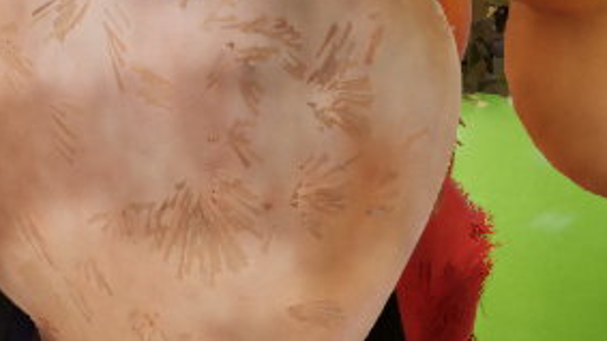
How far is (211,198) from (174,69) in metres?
0.011

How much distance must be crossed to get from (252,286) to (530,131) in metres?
0.046

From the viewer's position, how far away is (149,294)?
95mm

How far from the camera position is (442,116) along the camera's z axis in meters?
0.096

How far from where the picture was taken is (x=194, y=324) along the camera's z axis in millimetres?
95

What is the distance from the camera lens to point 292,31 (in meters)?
0.087

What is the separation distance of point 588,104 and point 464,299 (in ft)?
0.331

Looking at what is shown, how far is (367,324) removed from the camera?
3.88 inches

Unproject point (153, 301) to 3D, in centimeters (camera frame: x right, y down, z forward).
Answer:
(-1.3, 1.2, 9.5)

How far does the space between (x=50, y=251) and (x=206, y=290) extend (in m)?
0.016

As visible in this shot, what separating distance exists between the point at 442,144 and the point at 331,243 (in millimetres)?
14

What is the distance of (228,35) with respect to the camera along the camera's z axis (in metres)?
0.087

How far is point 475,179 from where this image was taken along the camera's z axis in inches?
11.95

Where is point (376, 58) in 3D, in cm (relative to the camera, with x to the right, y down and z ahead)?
(0.6, -0.9, 9.0)

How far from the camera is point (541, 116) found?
4.8 cm

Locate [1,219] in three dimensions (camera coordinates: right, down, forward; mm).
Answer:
(-28, 5, 100)

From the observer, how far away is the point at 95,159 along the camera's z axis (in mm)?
92
